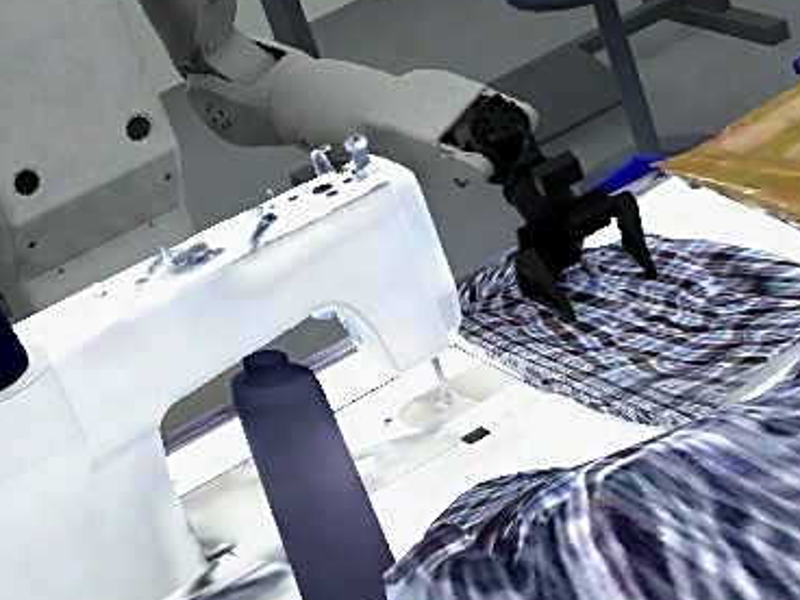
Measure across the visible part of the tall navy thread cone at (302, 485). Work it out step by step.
Physical size ≈ 7.5 cm
Edge pixels: (267, 498), (356, 467)
Apparent size = sqrt((356 - 267)^2 + (498 - 467)^2) = 94 px
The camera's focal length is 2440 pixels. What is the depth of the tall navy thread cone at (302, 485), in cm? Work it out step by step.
Distance from the camera = focal length * physical size / apparent size = 2440 * 7.5 / 94 = 194.7 cm
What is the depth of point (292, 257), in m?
2.117
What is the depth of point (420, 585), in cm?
190.1
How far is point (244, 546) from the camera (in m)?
2.166
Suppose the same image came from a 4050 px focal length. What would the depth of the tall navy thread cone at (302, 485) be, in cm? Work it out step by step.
Distance from the camera = focal length * physical size / apparent size = 4050 * 7.5 / 94 = 323.1 cm
